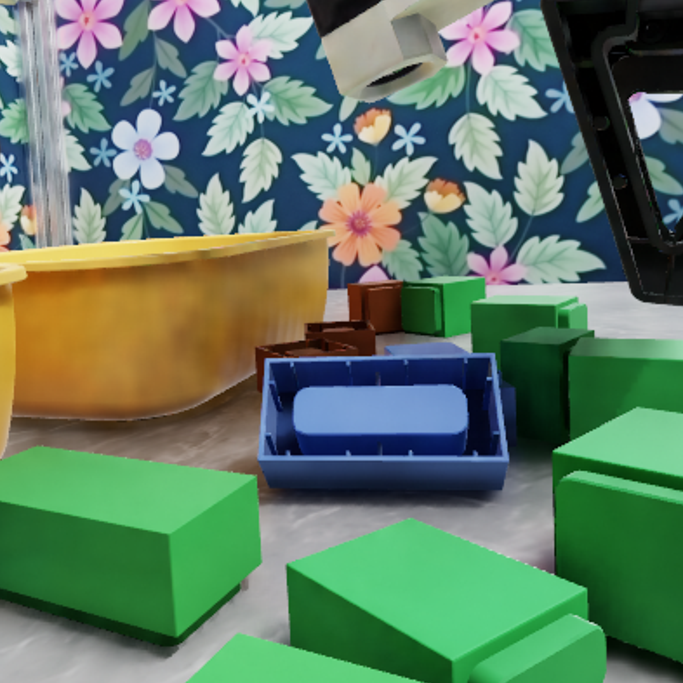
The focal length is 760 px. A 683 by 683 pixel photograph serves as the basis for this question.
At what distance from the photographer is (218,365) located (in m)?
0.306

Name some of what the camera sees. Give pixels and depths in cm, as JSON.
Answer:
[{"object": "blue toy brick", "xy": [435, 428], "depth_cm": 20.9}, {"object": "long green toy brick", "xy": [70, 520], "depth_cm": 14.3}, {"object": "reddish-brown toy brick", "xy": [386, 318], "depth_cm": 47.6}]

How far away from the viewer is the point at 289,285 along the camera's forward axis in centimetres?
37.8

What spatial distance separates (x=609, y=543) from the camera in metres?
0.139

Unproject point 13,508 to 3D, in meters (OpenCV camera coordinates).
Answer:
(-0.067, 0.034, 0.149)

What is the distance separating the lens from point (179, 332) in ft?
0.929

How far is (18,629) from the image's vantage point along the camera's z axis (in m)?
0.148

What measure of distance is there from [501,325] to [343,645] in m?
0.247

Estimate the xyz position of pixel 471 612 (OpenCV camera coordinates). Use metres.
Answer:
(0.019, 0.041, 0.125)

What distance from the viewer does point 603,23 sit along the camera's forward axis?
0.628 ft

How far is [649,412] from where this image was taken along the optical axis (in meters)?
0.172

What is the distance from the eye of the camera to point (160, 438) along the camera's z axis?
0.274 meters

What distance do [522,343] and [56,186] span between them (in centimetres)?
73.8
